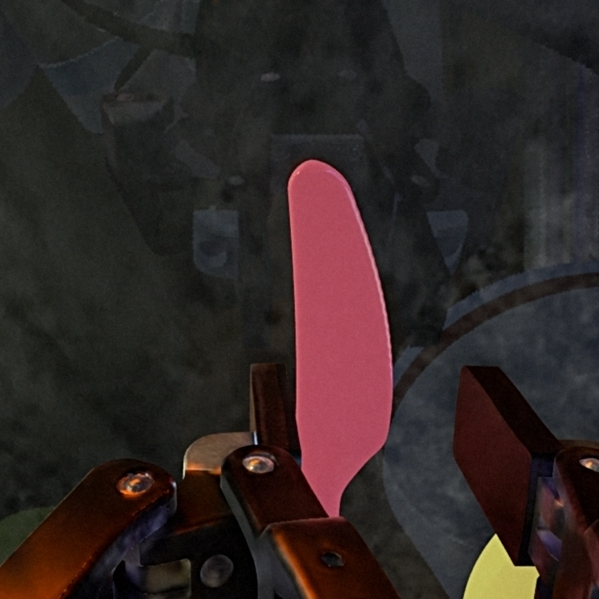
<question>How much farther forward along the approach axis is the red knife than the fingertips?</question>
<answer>Approx. 0.5 in.</answer>
